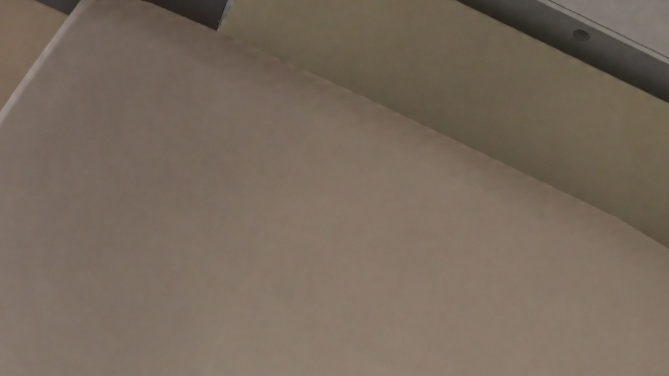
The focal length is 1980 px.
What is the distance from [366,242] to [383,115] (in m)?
0.031

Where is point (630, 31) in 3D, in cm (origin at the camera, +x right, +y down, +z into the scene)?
(7.4, -3.9, 49.6)

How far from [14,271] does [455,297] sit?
8.6 cm

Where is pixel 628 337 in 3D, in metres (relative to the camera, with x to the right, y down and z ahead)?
(0.058, 0.030, 0.393)

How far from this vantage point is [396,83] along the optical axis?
18.35 inches

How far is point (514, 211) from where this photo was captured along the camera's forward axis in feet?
1.303

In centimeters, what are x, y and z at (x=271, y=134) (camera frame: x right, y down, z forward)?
(-1.2, -1.1, 38.9)

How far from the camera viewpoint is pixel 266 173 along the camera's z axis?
383mm

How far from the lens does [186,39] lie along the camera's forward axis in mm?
399

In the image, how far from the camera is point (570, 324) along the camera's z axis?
390mm

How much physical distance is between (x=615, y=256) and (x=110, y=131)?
104 millimetres

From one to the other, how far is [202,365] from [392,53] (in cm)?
13.2

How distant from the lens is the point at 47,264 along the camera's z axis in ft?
1.189

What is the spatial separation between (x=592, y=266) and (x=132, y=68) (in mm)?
100

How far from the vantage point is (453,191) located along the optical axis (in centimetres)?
39.5

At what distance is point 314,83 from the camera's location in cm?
40.0

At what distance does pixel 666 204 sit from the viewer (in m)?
0.470
